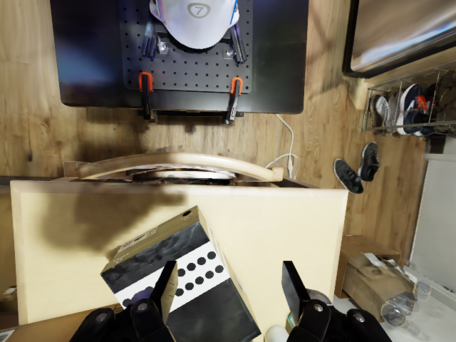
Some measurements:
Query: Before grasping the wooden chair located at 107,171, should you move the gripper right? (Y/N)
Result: N
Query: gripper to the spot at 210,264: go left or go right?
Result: left
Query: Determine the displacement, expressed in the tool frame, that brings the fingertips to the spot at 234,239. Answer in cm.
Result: right 1.6 / down 20.8 / forward 39.7
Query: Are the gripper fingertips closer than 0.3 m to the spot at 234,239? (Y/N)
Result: N
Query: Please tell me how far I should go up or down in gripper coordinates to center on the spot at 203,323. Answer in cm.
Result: down 33.5
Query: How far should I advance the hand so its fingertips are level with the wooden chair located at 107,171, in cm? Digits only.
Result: 26.1
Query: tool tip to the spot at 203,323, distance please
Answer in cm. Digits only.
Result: 41.9
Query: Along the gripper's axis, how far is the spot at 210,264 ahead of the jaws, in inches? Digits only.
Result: 10.1
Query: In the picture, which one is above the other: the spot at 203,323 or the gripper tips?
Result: the gripper tips
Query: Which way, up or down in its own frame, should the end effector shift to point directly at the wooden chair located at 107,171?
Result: up
